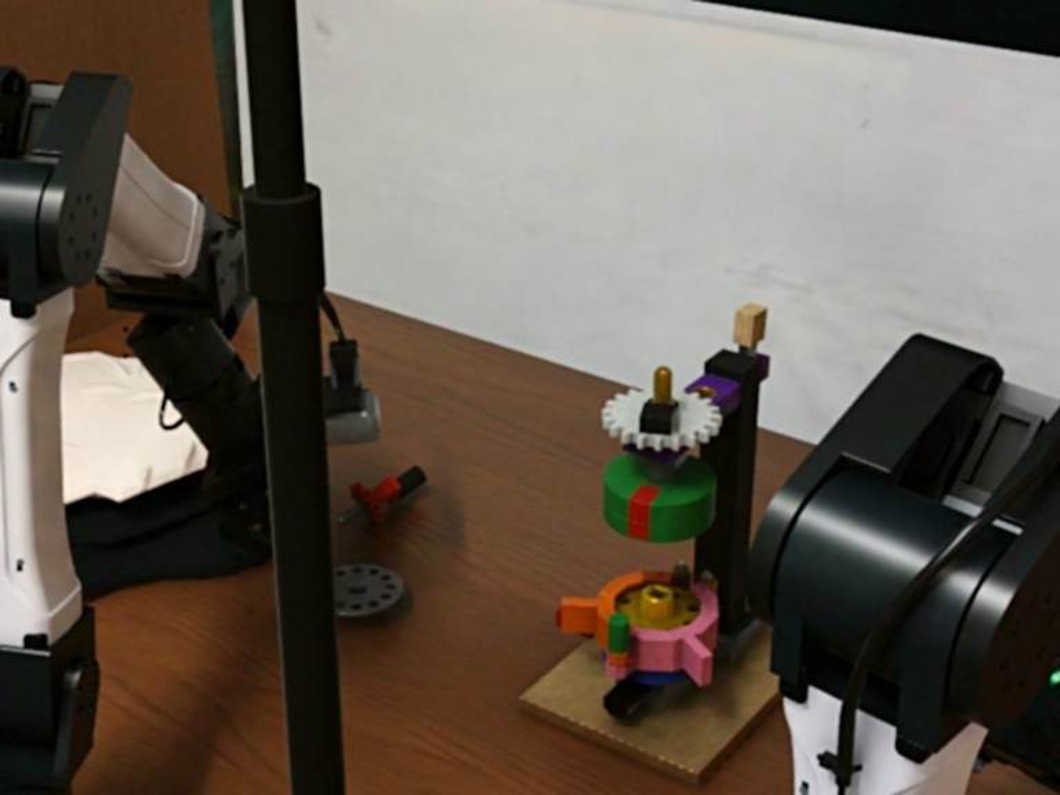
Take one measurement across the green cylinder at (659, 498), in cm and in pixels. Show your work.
Real size ≈ 7.0 cm
Edges: (603, 498), (714, 498)
Size in pixels = 714 - 603 = 111 px
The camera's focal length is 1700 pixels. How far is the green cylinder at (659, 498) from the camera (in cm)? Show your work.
Depth = focal length · real size / size in pixels = 1700 · 7.0 / 111 = 107.2 cm
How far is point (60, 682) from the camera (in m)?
0.932
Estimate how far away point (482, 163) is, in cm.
163.2
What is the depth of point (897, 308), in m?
1.418
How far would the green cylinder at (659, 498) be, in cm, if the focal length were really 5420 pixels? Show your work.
Depth = focal length · real size / size in pixels = 5420 · 7.0 / 111 = 341.8 cm
